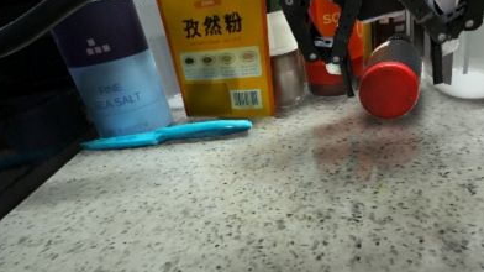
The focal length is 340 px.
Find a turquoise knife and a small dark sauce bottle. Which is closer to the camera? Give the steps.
Turquoise knife: at (217, 127), depth ≈ 32.6 cm
Small dark sauce bottle: at (400, 88), depth ≈ 28.2 cm
Depths: 28.2 < 32.6
Closer: small dark sauce bottle
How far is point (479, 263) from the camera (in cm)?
15.2
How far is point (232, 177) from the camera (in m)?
0.261
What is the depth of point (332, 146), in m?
0.276
